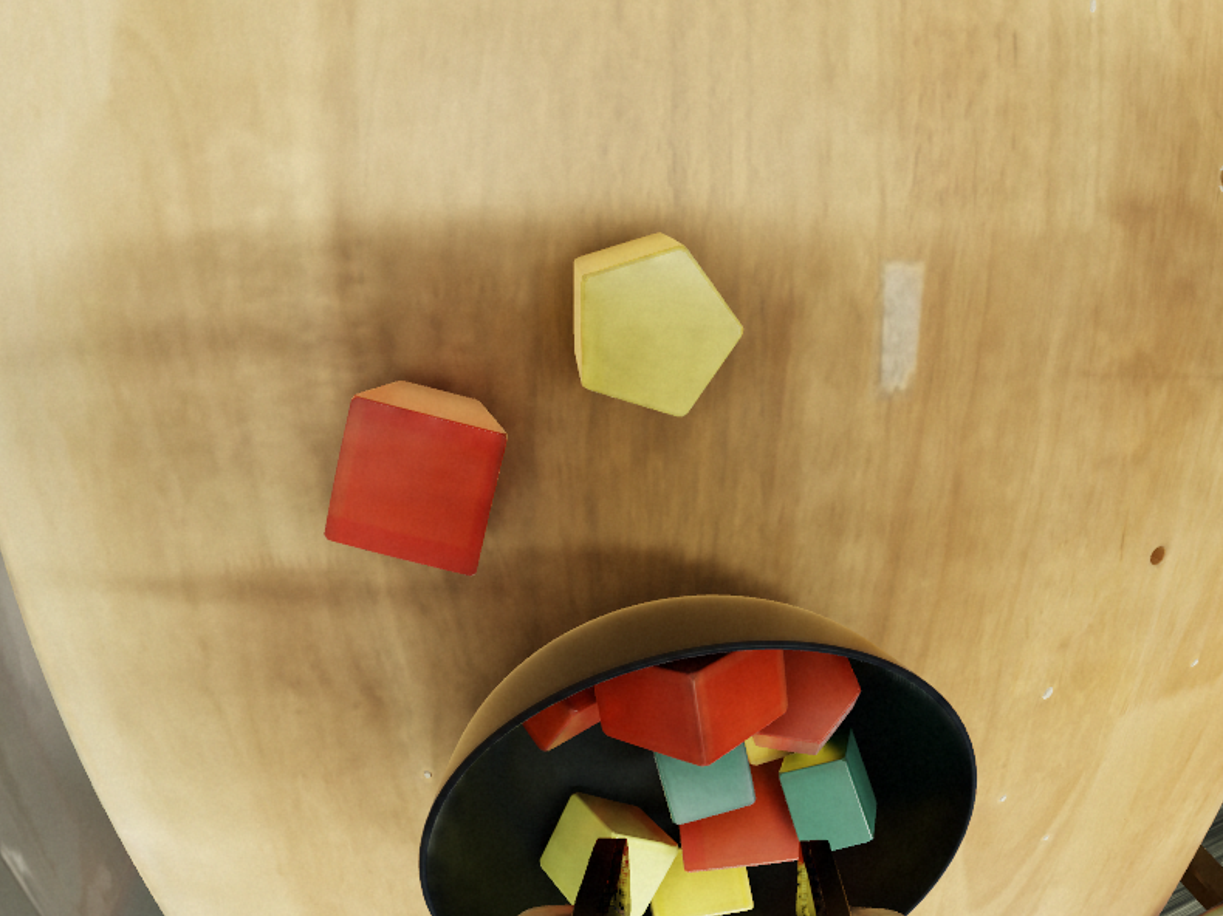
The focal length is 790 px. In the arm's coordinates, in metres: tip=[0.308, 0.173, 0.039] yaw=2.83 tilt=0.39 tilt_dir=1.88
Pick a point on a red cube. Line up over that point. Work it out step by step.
Red cube: at (409, 457)
Going straight down, the gripper lands at: (650, 657)
Offset right in the image ≈ -0.062 m
Offset up in the image ≈ 0.085 m
Image right, in the arm's axes = (cos(yaw), sin(yaw)) = (cos(2.83), sin(2.83)) = (-0.952, 0.307)
Image up, in the arm's axes = (-sin(yaw), cos(yaw)) = (-0.307, -0.952)
Move = offset right * image right + offset up * image up = -0.062 * (-0.952, 0.307) + 0.085 * (-0.307, -0.952) = (0.033, -0.100) m
Target = tip + move = (0.308, 0.173) + (0.033, -0.100) = (0.341, 0.073) m
Distance to move = sqrt(0.033^2 + (-0.100)^2) = 0.105 m
Lined up before the move (within 0.02 m)? 0.105 >= 0.02, so no
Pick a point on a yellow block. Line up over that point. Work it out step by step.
Yellow block: at (630, 331)
Going straight down, the gripper lands at: (650, 657)
Offset right in the image ≈ -0.006 m
Offset up in the image ≈ 0.115 m
Image right, in the arm's axes = (cos(yaw), sin(yaw)) = (cos(2.83), sin(2.83)) = (-0.952, 0.307)
Image up, in the arm's axes = (-sin(yaw), cos(yaw)) = (-0.307, -0.952)
Move = offset right * image right + offset up * image up = -0.006 * (-0.952, 0.307) + 0.115 * (-0.307, -0.952) = (-0.030, -0.111) m
Target = tip + move = (0.308, 0.173) + (-0.030, -0.111) = (0.278, 0.062) m
Distance to move = sqrt((-0.030)^2 + (-0.111)^2) = 0.115 m
Lined up before the move (within 0.02 m)? 0.115 >= 0.02, so no
